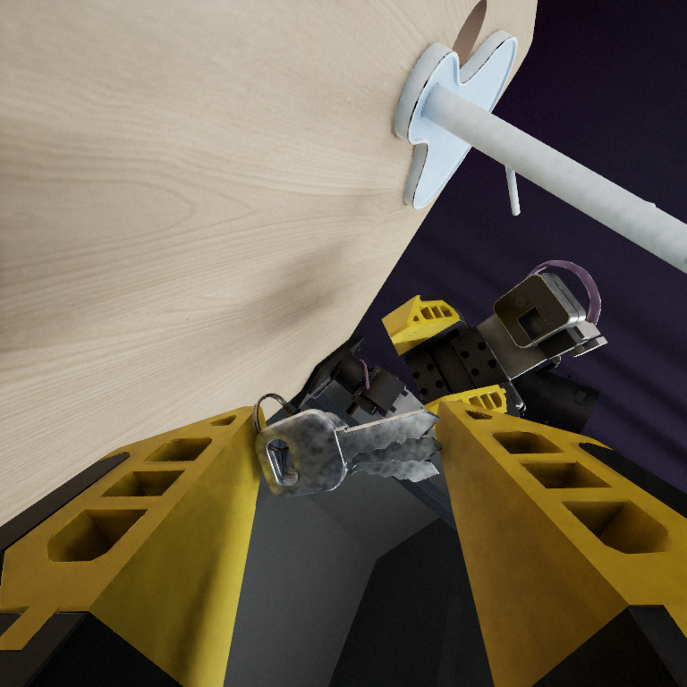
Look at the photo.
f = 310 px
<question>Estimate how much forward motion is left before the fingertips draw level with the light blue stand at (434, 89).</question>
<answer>8.2 in from the fingertips.</answer>
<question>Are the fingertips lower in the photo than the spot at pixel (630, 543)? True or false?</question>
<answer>False.</answer>
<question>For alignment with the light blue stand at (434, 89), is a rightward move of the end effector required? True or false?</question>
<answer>True.</answer>
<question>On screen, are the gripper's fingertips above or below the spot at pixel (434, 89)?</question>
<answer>In the image, the gripper's fingertips are below the spot at pixel (434, 89).</answer>
